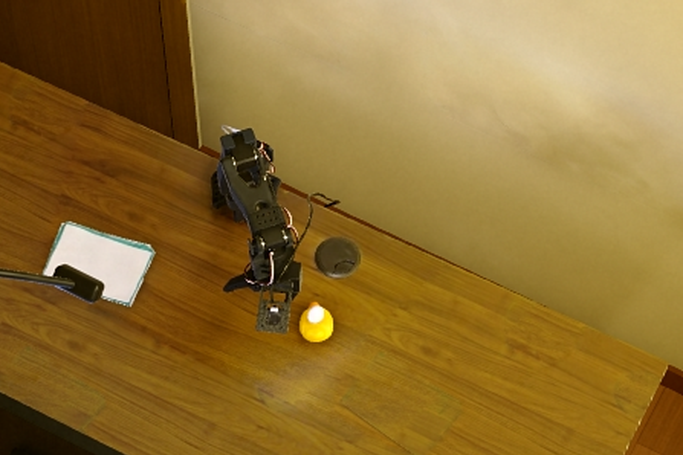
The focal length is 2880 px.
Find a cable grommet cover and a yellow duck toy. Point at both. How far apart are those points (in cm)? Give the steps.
Cable grommet cover: at (326, 264), depth ≈ 442.2 cm
Yellow duck toy: at (310, 318), depth ≈ 432.1 cm
Difference across the image ≈ 8.5 cm
Depth difference = 442.2 - 432.1 = 10.1 cm
Straight-line distance = √(difference across the image² + depth difference²) = √(8.5² + 10.1²) = 13.2 cm
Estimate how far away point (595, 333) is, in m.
4.368
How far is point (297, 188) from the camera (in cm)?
564.4
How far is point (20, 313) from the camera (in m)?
4.398
